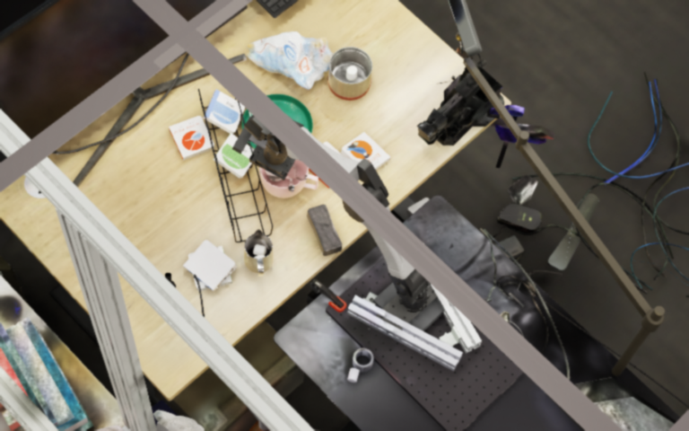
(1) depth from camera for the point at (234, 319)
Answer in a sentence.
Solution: The distance from the camera to the point at (234, 319) comes out to 3.4m.
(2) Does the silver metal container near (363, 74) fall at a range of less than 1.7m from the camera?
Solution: No
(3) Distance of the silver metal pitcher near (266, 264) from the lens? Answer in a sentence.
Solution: From the viewpoint of this photo, the silver metal pitcher near (266, 264) is 3.4m away.
